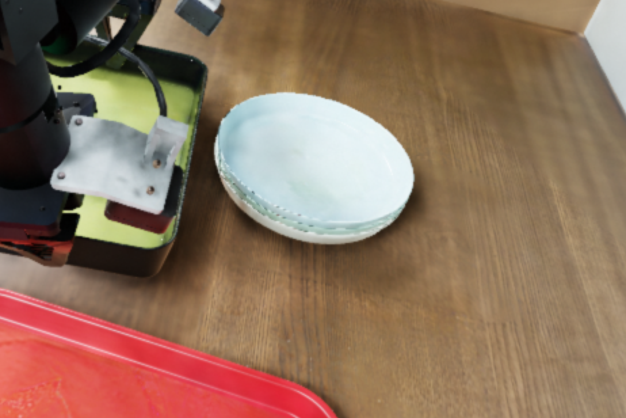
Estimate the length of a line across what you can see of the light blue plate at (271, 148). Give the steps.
Physical size: about 18.6 cm
Edge pixels: (218, 129), (410, 193)
Size in the image = sqrt((410 - 218)^2 + (193 - 129)^2) = 202 px
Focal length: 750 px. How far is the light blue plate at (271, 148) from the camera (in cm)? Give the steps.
Depth = focal length * physical size / size in the image = 750 * 18.6 / 202 = 69.1 cm
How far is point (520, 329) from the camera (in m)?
0.618
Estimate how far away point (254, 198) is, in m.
0.626
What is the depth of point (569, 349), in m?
0.612
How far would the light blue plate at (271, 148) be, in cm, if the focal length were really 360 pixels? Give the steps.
Depth = focal length * physical size / size in the image = 360 * 18.6 / 202 = 33.1 cm
